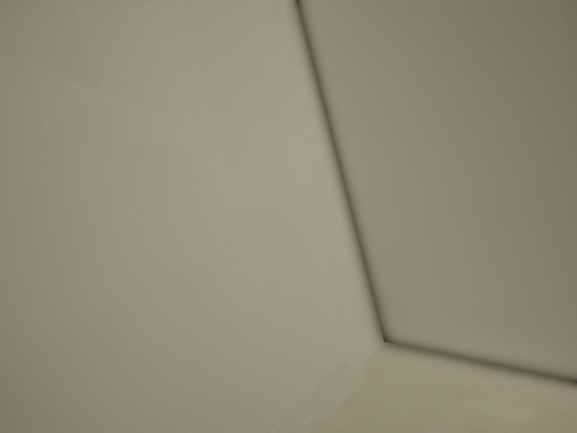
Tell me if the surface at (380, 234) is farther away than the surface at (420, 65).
Yes.
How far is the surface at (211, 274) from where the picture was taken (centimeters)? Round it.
34 cm.
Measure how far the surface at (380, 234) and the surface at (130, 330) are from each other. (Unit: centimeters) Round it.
12 cm.
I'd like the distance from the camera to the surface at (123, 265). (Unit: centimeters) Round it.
31 cm.
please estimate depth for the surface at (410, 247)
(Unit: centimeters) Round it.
38 cm.
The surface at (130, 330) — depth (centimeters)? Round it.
32 cm.
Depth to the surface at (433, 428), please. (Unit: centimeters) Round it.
35 cm.
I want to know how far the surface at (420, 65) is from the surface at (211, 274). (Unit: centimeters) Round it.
10 cm.
